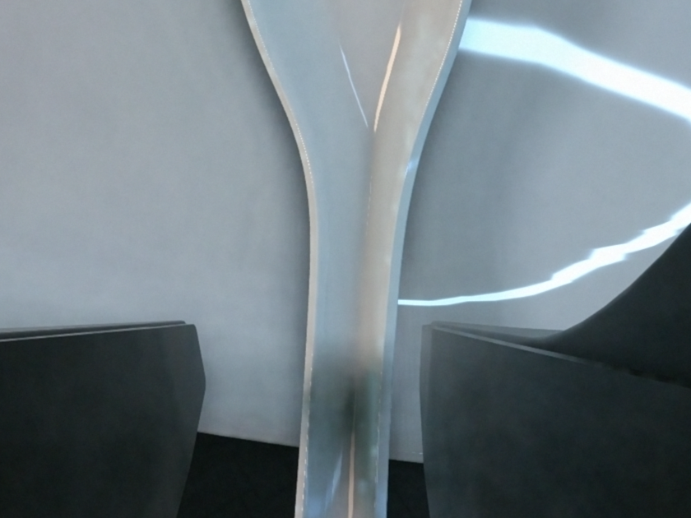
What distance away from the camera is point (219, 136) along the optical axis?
14.6 cm

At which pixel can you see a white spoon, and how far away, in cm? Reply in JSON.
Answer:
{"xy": [396, 37], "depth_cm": 13.9}

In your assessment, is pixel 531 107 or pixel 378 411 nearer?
pixel 378 411

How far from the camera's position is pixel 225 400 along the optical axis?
0.135m

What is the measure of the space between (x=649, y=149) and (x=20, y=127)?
10.5 cm

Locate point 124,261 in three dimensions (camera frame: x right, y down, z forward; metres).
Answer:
(-0.037, 0.001, 0.145)

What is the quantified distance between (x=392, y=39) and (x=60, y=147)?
58 mm

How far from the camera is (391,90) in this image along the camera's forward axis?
0.140m

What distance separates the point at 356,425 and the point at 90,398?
0.060 meters

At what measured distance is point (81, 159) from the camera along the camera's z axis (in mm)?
146

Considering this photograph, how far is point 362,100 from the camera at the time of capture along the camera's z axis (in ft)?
0.465

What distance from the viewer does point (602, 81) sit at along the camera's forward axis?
0.470ft

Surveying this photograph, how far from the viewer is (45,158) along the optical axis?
0.481ft

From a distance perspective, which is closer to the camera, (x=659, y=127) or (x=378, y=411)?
(x=378, y=411)

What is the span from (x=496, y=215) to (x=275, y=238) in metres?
0.037

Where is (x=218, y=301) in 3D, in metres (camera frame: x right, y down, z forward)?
(-0.021, 0.007, 0.144)

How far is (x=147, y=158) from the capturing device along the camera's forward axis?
14.6cm
